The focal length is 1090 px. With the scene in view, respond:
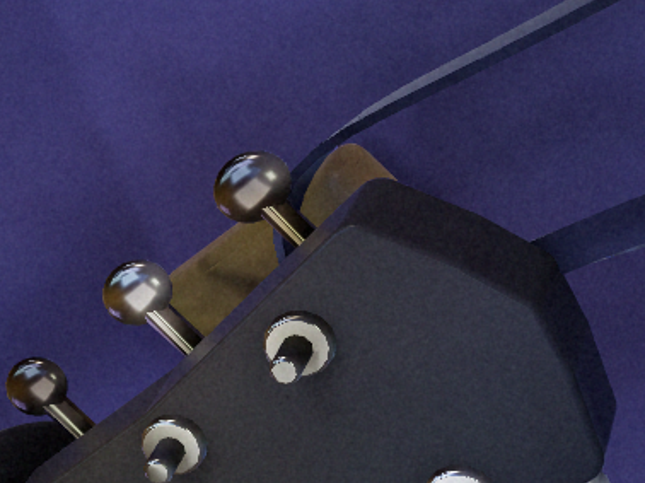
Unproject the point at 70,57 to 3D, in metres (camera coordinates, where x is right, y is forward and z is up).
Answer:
(-0.080, 0.340, 0.059)

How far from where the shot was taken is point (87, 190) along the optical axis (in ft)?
1.241

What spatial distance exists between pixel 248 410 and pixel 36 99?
18.9 centimetres

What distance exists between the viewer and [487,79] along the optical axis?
0.283m

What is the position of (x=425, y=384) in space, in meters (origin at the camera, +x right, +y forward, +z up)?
(0.018, 0.199, -0.025)

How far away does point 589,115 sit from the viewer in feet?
0.912

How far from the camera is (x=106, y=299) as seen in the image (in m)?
0.225

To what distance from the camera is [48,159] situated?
377 millimetres

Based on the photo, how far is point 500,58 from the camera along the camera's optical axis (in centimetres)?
21.1

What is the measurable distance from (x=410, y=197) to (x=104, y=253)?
22.4 centimetres

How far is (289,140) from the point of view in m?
0.325

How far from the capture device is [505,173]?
0.300 meters

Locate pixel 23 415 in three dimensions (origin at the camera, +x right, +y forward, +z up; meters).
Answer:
(-0.138, 0.499, -0.080)

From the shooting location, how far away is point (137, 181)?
0.365 metres

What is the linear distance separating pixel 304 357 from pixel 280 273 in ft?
0.054

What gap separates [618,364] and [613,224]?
0.151 metres
